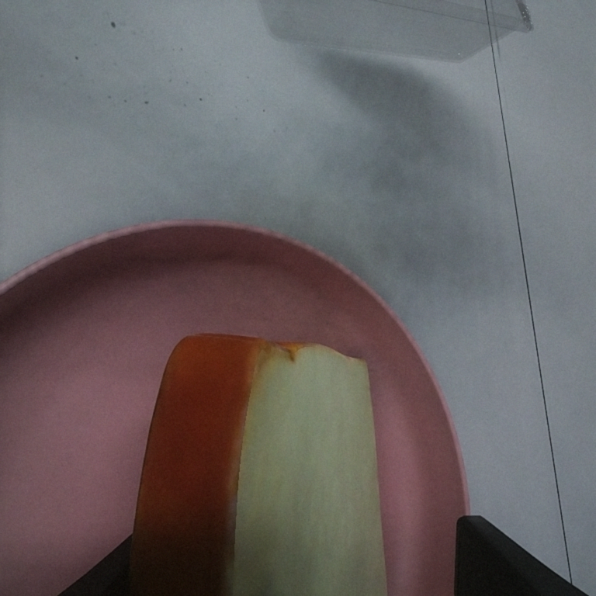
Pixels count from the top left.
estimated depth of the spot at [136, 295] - 0.179 m
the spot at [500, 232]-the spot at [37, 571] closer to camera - the spot at [37, 571]
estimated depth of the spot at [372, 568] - 0.173 m
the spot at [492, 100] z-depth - 0.373 m
